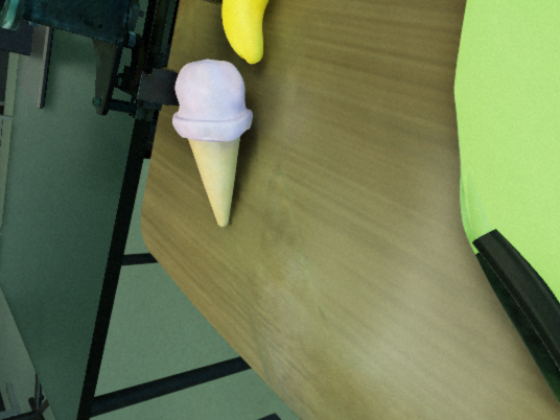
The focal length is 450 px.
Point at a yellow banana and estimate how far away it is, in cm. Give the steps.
Position in the image: (239, 1)
Endpoints: (222, 3), (263, 13)
Size in the image = √((263 - 222)² + (13 - 3)²) = 42 px
True size ≈ 2.1 cm
Distance from the camera = focal length · true size / size in the image = 450 · 2.1 / 42 = 22.5 cm
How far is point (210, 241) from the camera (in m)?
0.280
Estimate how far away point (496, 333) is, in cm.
15.4
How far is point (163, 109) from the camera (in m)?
0.322
